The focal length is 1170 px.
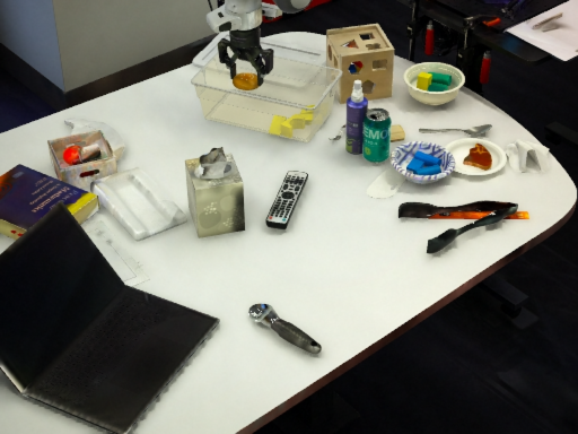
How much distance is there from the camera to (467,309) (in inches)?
136.70

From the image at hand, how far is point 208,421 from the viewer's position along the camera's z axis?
2.13m

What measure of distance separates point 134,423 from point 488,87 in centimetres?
272.1

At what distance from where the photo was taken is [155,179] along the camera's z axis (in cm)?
272.8

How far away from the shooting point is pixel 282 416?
123.01 inches

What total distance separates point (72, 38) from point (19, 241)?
2.05 metres

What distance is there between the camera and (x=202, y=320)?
91.38 inches

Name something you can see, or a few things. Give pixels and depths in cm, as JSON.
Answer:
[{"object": "black laptop", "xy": [131, 336], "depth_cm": 228.5}, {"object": "remote control", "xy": [281, 209], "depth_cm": 258.8}, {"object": "tissue box", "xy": [215, 199], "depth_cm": 249.7}, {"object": "toy bun", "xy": [248, 85], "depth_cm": 289.4}]

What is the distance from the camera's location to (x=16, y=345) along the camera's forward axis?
218.8 centimetres

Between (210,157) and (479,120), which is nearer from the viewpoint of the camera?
(210,157)

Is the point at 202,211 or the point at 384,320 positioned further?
the point at 202,211

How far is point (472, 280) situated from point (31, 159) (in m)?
1.10

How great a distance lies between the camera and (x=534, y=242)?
255.0 cm

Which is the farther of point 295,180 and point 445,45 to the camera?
point 445,45

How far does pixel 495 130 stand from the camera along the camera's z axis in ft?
9.43

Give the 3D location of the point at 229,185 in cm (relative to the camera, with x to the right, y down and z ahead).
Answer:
(-12.6, -6.6, 248.6)

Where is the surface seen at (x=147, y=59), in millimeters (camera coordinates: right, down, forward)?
(-539, -599, 4438)

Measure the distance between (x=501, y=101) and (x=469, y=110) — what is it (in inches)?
58.72
